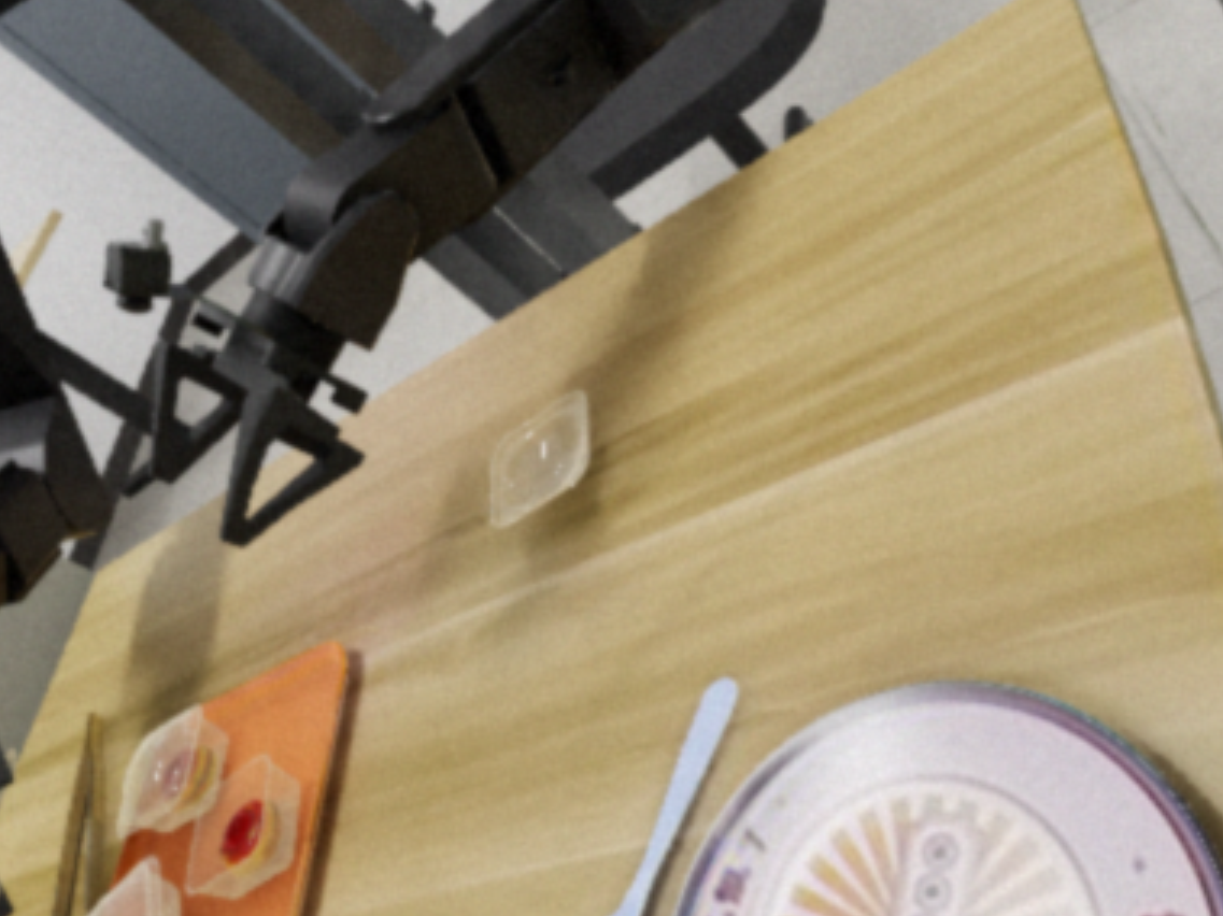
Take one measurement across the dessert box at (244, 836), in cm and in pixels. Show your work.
Physical span ≈ 8.1 cm
Edges: (234, 899), (258, 755)
Apparent span = √((258 - 234)² + (899 - 755)²) = 146 px
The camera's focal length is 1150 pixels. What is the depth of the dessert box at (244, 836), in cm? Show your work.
Distance from the camera = focal length · physical span / apparent span = 1150 · 8.1 / 146 = 63.8 cm
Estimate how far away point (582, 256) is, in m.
1.04
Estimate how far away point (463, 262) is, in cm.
105.5
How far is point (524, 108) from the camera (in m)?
0.65
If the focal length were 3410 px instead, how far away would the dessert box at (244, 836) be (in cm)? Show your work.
Distance from the camera = focal length · physical span / apparent span = 3410 · 8.1 / 146 = 189.2 cm
